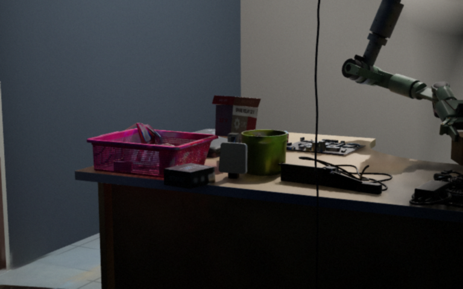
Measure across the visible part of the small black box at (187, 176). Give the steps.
True span: about 13.0 cm
Opposite edges: (164, 177), (215, 175)
Span in the image = sqrt((215 - 164)^2 + (177 - 175)^2) = 51 px
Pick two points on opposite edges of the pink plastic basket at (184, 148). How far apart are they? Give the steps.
True span: about 31.1 cm
Opposite edges: (92, 148), (206, 157)
Span in the image = sqrt((206 - 92)^2 + (157 - 148)^2) = 114 px
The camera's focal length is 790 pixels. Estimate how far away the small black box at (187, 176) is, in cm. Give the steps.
Distance = focal length * true span / span in the image = 790 * 13.0 / 51 = 201.4 cm
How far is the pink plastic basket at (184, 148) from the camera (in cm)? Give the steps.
Distance = focal length * true span / span in the image = 790 * 31.1 / 114 = 215.5 cm
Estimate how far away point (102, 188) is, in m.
2.222
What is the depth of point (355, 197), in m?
1.863
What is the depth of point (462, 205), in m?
1.782
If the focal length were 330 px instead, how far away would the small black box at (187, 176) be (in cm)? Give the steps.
Distance = focal length * true span / span in the image = 330 * 13.0 / 51 = 84.1 cm
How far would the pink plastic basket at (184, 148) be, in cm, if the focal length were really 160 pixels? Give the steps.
Distance = focal length * true span / span in the image = 160 * 31.1 / 114 = 43.6 cm
